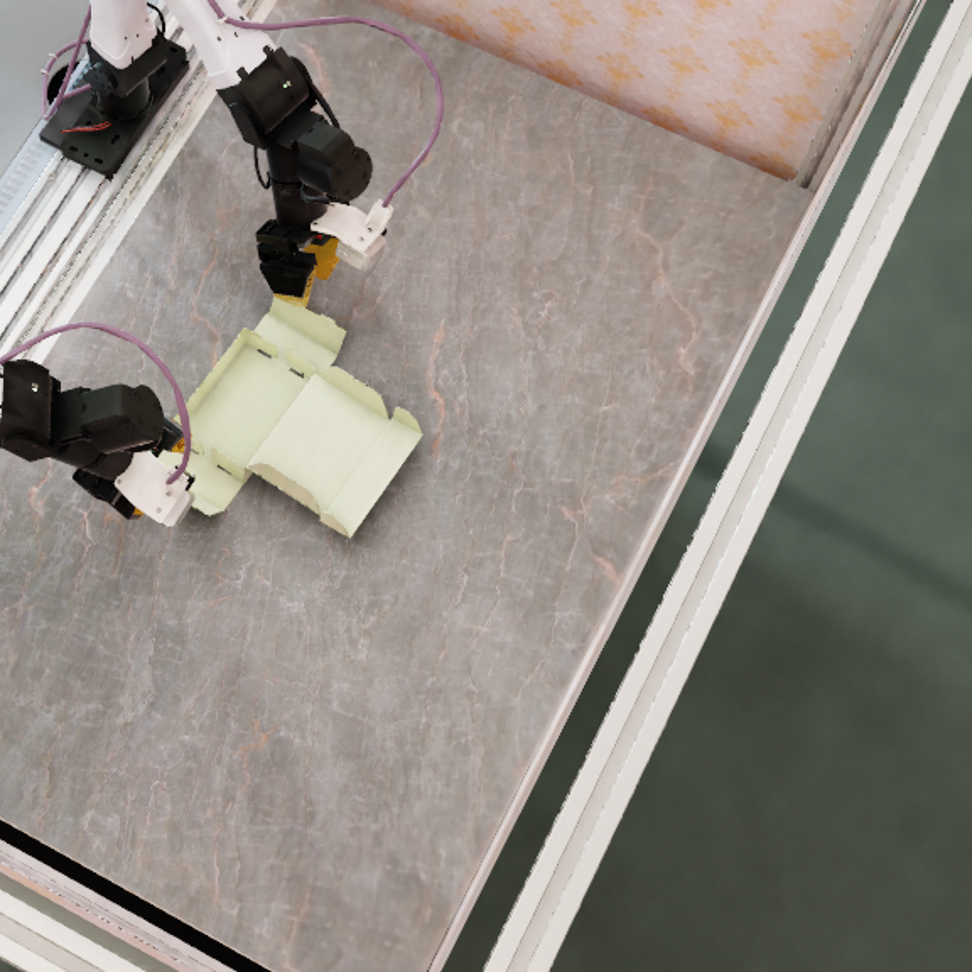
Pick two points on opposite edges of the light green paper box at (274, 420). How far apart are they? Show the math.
True span ~ 24.8 cm
Endpoints: (208, 374), (380, 495)
Apparent span = sqrt((380 - 208)**2 + (495 - 374)**2) = 210 px
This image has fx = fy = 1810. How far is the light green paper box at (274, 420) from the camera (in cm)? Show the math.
Depth = focal length * true span / apparent span = 1810 * 24.8 / 210 = 213.8 cm
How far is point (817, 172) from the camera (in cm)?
211.9
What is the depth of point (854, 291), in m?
1.07
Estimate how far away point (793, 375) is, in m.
1.06
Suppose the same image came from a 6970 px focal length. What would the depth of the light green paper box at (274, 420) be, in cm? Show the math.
Depth = focal length * true span / apparent span = 6970 * 24.8 / 210 = 823.1 cm
